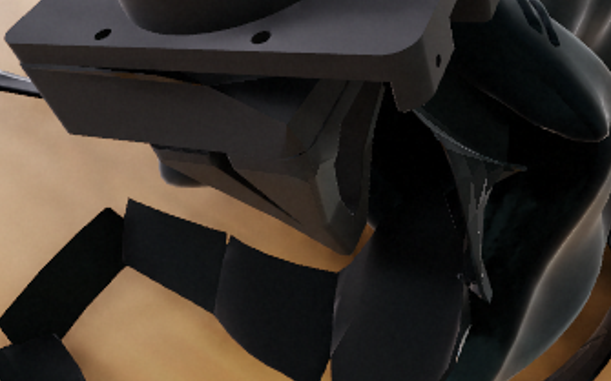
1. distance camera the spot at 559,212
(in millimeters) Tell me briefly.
Looks like 234 mm.
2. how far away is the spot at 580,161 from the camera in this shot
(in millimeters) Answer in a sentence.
I'd say 222 mm.
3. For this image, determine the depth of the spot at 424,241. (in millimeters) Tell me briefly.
About 205 mm from the camera.
